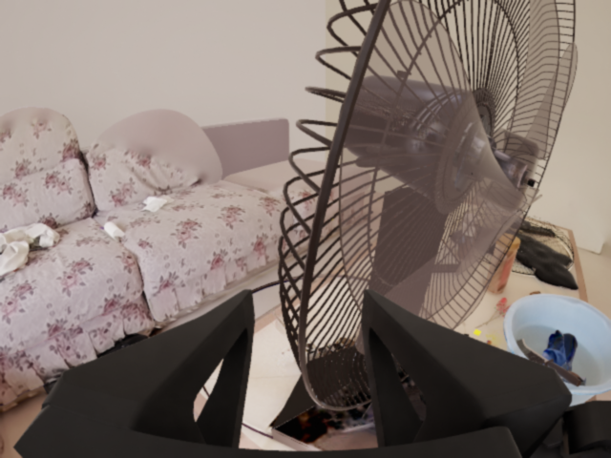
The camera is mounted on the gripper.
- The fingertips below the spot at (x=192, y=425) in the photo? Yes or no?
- no
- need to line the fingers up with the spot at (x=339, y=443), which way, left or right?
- right
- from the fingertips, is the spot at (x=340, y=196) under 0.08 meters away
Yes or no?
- yes
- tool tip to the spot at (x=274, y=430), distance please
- 0.386 meters
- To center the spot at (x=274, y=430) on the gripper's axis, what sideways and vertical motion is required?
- left: 0.046 meters; down: 0.352 meters
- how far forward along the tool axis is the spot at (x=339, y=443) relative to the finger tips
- 0.127 meters
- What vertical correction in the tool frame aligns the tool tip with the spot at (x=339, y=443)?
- down: 0.347 meters
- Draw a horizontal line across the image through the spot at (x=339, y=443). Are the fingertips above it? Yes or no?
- yes
